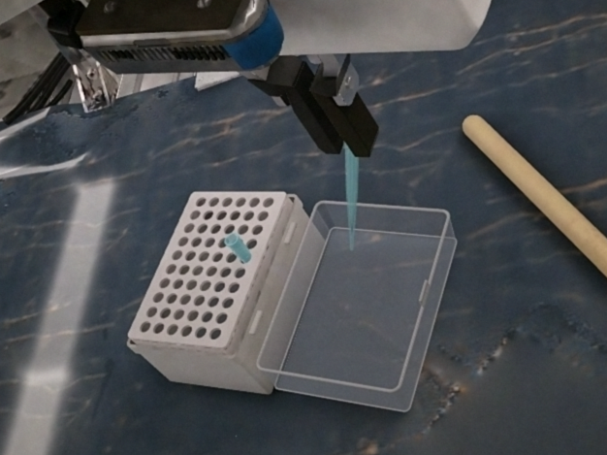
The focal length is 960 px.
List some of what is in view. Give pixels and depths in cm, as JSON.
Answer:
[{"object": "wooden stick", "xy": [600, 244], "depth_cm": 53.1}, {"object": "white pipette tip box", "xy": [220, 322], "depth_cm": 63.5}]

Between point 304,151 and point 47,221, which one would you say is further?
point 47,221

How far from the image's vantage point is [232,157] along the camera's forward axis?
0.732 metres

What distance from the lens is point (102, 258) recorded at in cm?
72.6

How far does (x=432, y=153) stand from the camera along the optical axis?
2.120 ft

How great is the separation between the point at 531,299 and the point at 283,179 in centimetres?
21.8

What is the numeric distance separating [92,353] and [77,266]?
90mm

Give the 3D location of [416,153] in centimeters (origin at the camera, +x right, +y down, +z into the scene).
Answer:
(7.7, -5.0, 65.3)

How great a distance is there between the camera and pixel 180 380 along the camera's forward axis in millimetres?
616

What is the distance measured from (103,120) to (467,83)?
33.3 cm

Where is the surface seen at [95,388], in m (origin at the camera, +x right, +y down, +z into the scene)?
(-0.142, 0.110, 0.650)

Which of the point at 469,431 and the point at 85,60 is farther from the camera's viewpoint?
the point at 85,60

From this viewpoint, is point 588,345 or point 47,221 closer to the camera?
point 588,345

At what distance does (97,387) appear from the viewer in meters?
0.650

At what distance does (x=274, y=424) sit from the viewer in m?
0.571

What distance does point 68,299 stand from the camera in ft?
2.347

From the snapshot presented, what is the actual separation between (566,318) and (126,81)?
0.481m

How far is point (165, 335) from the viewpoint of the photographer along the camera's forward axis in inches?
22.47
